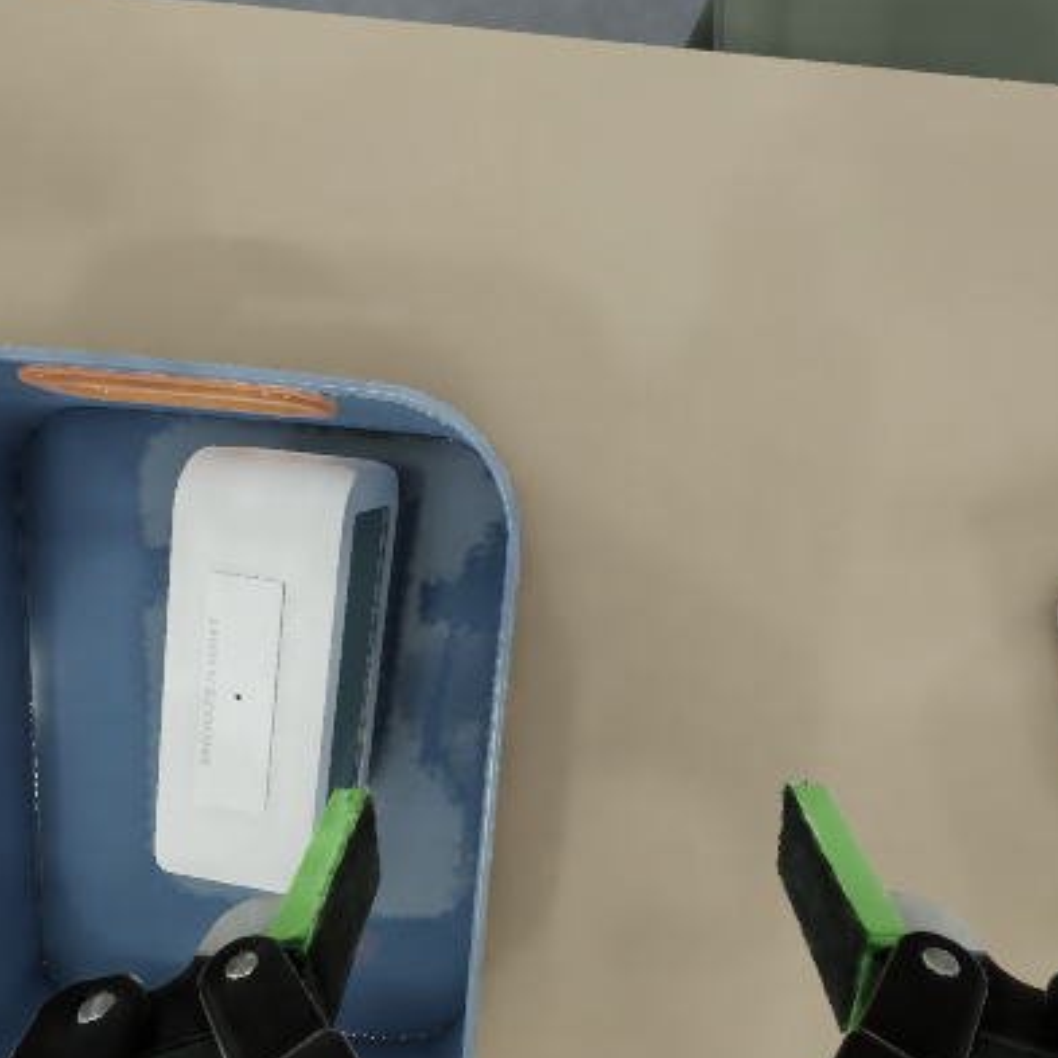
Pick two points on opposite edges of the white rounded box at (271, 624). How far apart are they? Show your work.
True size ≈ 12.9 cm
Edge pixels: (243, 885), (291, 452)
Apparent size = √((291 - 243)² + (885 - 452)²) = 436 px
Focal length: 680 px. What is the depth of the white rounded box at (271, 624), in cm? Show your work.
Depth = focal length × true size / apparent size = 680 × 12.9 / 436 = 20.1 cm
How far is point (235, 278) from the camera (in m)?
0.249
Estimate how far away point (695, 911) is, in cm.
29.2
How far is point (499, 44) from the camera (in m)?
0.234
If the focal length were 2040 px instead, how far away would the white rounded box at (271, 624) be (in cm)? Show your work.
Depth = focal length × true size / apparent size = 2040 × 12.9 / 436 = 60.4 cm
